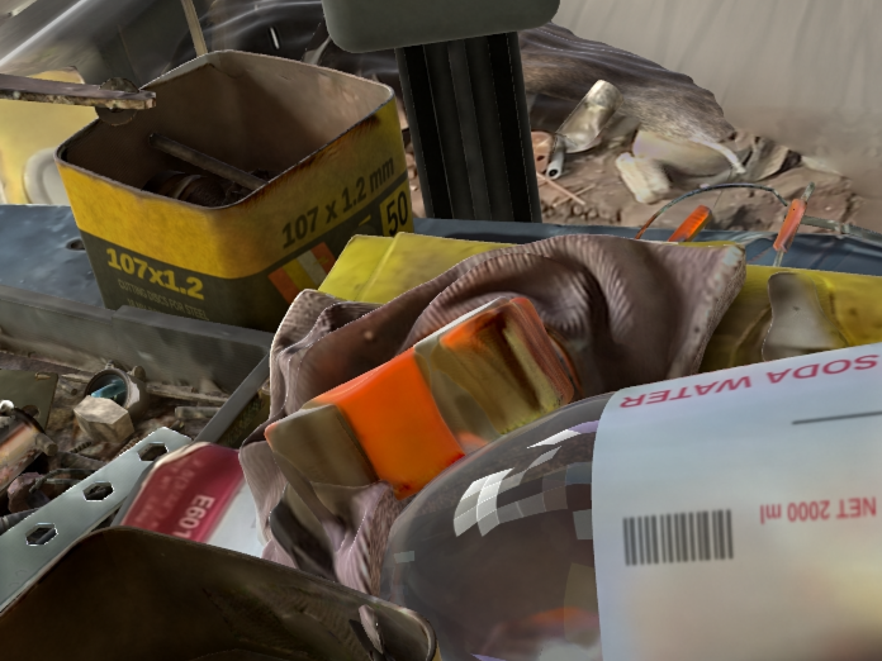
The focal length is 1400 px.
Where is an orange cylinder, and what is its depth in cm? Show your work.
Location: (444, 385)
Endpoints: (296, 492), (546, 332)
Apparent span = sqrt((546 - 296)^2 + (492 - 332)^2) = 297 px
Physical span ≈ 9.6 cm
Distance = focal length * physical span / apparent span = 1400 * 9.6 / 297 = 45.3 cm
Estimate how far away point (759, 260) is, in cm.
71.4
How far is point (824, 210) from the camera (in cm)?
240.7
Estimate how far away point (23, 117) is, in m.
2.349
